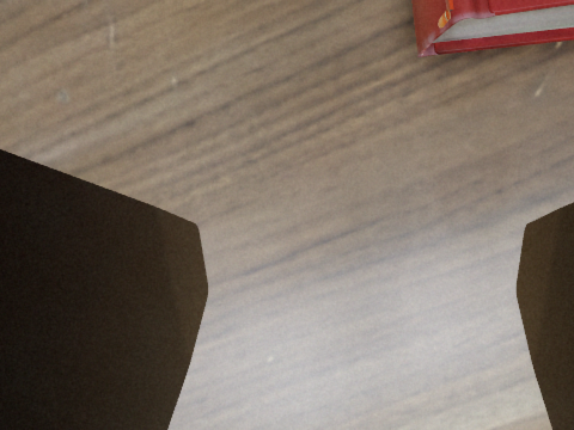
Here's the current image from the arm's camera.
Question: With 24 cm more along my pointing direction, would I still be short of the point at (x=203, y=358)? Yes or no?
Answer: No

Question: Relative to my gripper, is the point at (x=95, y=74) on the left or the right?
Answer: Left

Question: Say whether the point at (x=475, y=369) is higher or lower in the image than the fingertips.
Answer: Lower

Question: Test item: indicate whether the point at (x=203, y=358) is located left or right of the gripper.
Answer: Left

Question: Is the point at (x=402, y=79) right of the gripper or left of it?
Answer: Right

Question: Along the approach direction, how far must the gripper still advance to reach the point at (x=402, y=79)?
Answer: 16.1 cm

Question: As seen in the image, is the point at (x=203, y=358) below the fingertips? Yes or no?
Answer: Yes

